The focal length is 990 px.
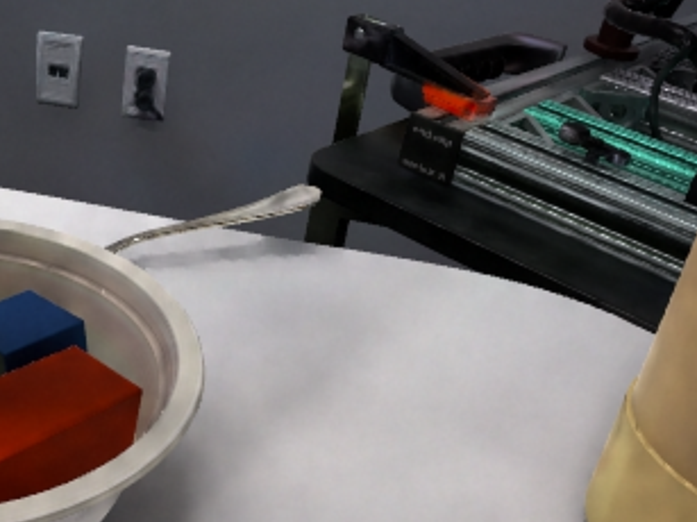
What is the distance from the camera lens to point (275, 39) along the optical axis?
156.0cm

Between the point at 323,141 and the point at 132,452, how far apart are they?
141.2 cm

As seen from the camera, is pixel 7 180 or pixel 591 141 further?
pixel 7 180

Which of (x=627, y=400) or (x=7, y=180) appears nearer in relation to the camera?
(x=627, y=400)

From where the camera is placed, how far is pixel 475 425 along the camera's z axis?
0.400 m

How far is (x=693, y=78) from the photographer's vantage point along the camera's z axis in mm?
810

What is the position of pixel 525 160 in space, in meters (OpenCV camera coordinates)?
(0.100, -0.058, 0.570)

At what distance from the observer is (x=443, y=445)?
1.262 feet

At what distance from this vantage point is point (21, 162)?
1650 millimetres

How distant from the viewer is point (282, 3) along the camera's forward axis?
5.028 ft

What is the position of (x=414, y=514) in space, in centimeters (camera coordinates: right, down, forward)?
(2.3, 8.8, 34.8)

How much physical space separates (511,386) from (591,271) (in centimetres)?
13.1

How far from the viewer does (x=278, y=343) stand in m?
0.423

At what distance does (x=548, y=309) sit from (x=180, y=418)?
26.8 cm

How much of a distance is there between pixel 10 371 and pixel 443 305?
0.795 feet

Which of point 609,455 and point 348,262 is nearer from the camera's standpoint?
point 609,455

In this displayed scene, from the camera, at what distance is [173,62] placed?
1.573 meters
